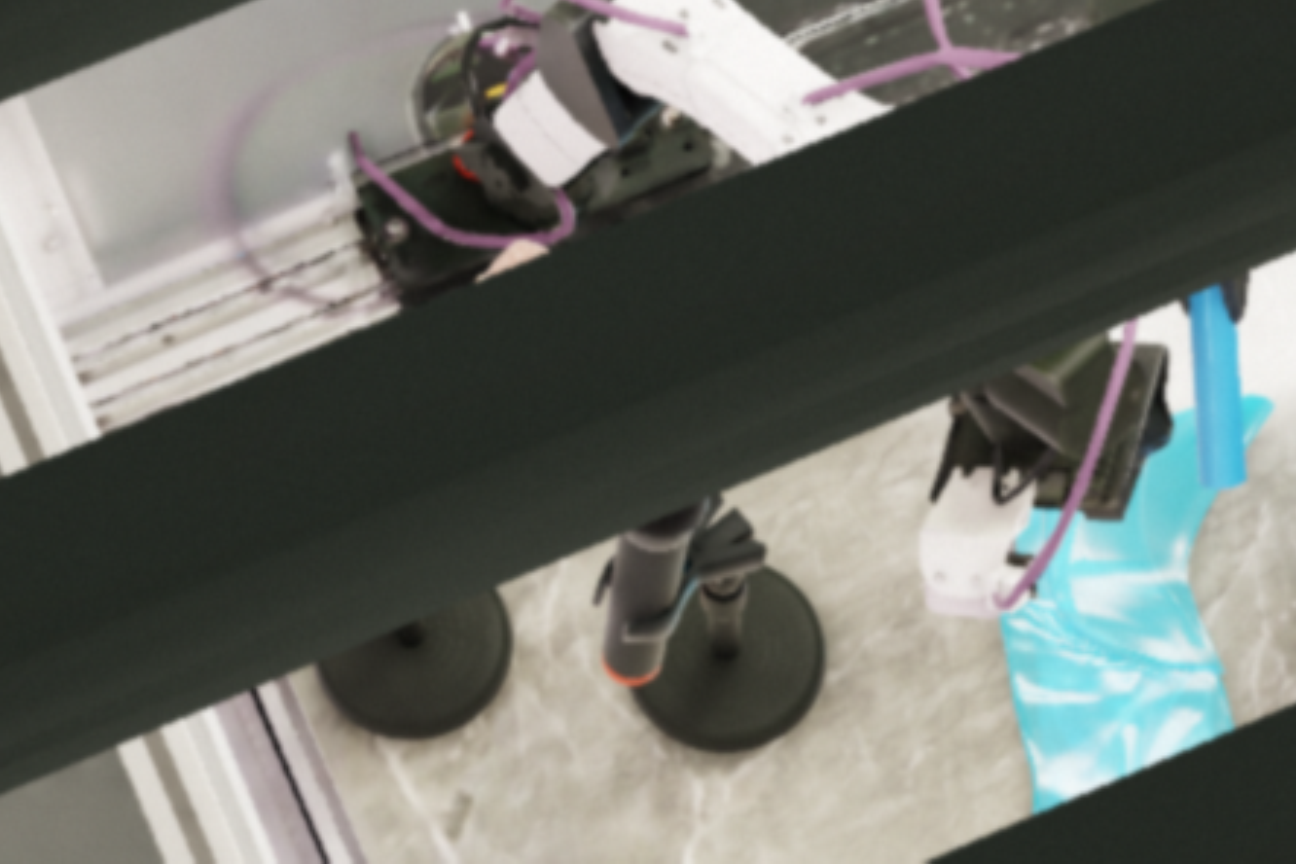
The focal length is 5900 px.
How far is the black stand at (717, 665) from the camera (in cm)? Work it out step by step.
True span: about 11.4 cm
Endpoints: (669, 737), (781, 572)
Span in pixels = sqrt((781 - 669)^2 + (737 - 572)^2) = 199 px
Depth = focal length * true span / span in pixels = 5900 * 11.4 / 199 = 338.0 cm
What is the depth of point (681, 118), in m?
3.414
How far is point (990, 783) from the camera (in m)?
3.292
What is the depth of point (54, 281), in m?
3.411
